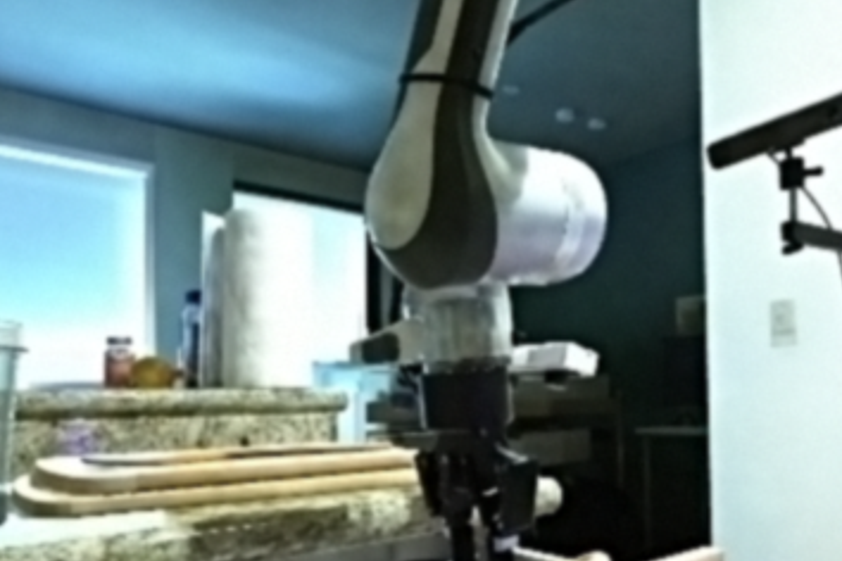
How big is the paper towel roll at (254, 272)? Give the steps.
True size: about 27.7 cm
Endpoints: (254, 207), (254, 389)
Size in pixels = 389 - 207 = 182 px
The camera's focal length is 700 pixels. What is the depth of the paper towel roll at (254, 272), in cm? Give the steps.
Distance from the camera = focal length * true size / size in pixels = 700 * 27.7 / 182 = 106.5 cm
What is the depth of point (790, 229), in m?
0.698
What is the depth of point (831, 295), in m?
1.713
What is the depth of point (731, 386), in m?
1.907
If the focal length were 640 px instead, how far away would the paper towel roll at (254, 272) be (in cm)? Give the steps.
Distance from the camera = focal length * true size / size in pixels = 640 * 27.7 / 182 = 97.4 cm
